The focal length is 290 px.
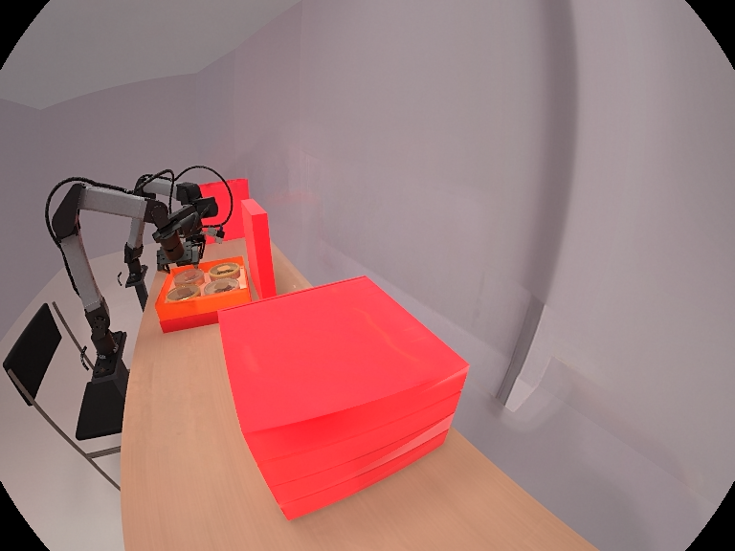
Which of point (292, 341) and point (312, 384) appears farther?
point (292, 341)

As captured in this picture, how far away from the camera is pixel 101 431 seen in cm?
62.2

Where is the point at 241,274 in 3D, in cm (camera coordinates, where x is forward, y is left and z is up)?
(93.2, 43.2, 0.5)

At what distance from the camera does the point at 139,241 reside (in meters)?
0.957

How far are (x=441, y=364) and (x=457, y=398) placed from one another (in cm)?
7.4

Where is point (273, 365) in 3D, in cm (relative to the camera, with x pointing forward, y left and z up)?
(32.8, 11.4, -11.0)

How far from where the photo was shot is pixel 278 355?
34.7 cm

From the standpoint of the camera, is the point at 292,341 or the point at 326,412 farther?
the point at 292,341

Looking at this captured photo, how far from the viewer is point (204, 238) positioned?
93.8 centimetres

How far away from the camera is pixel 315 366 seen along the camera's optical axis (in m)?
0.331

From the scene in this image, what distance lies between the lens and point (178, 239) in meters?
0.656

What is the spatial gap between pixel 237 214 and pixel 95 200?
100.5 cm

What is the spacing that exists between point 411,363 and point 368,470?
169 millimetres

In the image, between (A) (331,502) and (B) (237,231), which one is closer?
(A) (331,502)

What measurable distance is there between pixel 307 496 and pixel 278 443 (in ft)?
0.419

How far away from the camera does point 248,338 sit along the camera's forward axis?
375mm

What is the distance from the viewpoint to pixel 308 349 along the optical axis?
360mm

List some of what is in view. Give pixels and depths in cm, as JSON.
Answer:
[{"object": "chair", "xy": [44, 328], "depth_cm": 60.3}, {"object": "round container", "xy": [227, 268], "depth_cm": 89.9}]
